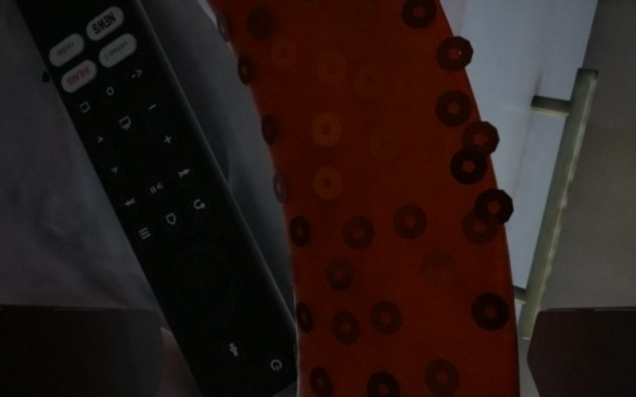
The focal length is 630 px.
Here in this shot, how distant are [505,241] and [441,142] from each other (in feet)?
0.047

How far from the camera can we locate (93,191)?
233 millimetres

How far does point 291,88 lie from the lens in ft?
0.288

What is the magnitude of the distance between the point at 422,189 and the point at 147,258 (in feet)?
0.446

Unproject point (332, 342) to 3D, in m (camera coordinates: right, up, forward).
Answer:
(0.002, -0.020, 0.086)

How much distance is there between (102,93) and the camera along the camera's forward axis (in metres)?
0.193

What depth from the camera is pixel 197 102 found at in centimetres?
20.8

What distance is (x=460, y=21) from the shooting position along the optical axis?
0.191 metres

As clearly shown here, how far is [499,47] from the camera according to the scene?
23.1 cm

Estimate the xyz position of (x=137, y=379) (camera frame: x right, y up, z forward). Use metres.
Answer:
(-0.026, -0.026, 0.091)

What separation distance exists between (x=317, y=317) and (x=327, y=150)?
2.3 centimetres

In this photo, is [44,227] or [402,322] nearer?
[402,322]

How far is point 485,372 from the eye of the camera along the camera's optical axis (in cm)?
7.6

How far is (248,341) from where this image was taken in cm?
18.9

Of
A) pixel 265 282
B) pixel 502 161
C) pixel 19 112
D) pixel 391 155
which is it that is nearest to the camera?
pixel 391 155

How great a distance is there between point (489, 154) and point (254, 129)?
12.6 cm

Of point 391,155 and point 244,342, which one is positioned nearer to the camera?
point 391,155

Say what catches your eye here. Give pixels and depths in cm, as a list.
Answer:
- black remote control [229, 290]: 18.8 cm
